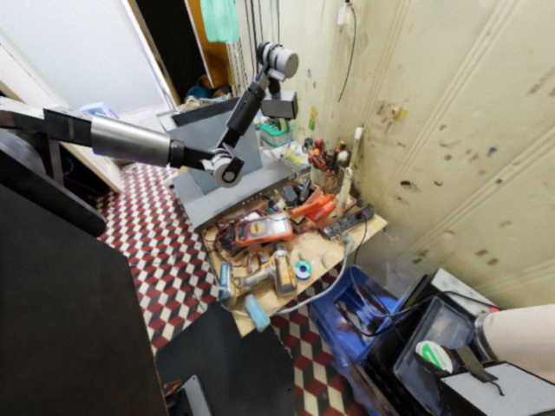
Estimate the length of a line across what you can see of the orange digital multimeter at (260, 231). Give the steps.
Real size ~ 19.2 cm
Edge pixels: (235, 237), (291, 225)
Apparent size = sqrt((291 - 235)**2 + (237 - 225)**2) = 57 px
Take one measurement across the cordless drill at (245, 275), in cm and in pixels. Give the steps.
Real size ~ 21.6 cm
Edge pixels: (219, 281), (292, 266)
Apparent size = sqrt((292 - 219)**2 + (281 - 266)**2) = 75 px
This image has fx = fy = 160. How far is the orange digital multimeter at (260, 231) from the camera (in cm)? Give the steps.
Depth = focal length * real size / apparent size = 160 * 19.2 / 57 = 53.9 cm
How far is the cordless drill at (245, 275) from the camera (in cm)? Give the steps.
Depth = focal length * real size / apparent size = 160 * 21.6 / 75 = 46.1 cm
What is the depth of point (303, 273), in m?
0.518
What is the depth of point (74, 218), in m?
0.230
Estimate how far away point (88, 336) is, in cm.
14.3
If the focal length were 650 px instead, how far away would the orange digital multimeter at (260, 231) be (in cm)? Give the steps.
Depth = focal length * real size / apparent size = 650 * 19.2 / 57 = 218.9 cm
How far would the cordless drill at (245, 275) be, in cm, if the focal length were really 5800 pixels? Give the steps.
Depth = focal length * real size / apparent size = 5800 * 21.6 / 75 = 1670.4 cm
